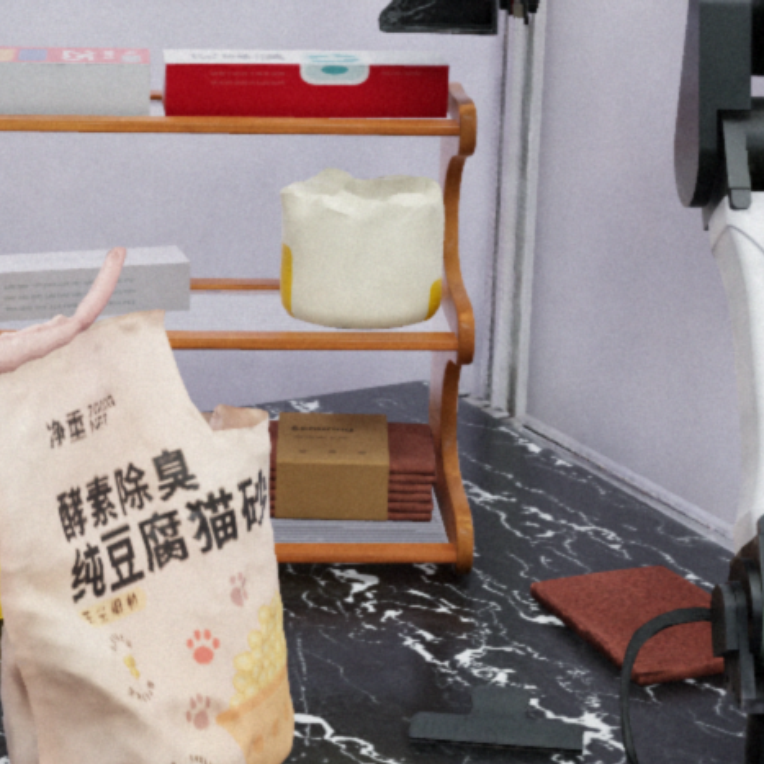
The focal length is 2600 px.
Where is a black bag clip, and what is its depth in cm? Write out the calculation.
Location: (499, 728)
Endpoints: (418, 711), (577, 723)
Span in pixels = √((577 - 418)² + (723 - 711)²) = 159 px
True span ≈ 9.3 cm
Depth = focal length · true span / span in pixels = 2600 · 9.3 / 159 = 152.1 cm
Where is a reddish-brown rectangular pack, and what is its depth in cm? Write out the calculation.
Location: (349, 473)
Endpoints: (276, 465), (389, 468)
Span in pixels = √((389 - 276)² + (468 - 465)²) = 113 px
True span ≈ 7.7 cm
Depth = focal length · true span / span in pixels = 2600 · 7.7 / 113 = 177.2 cm
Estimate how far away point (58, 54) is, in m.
1.737
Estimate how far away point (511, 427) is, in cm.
204.9
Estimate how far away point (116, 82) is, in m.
1.719
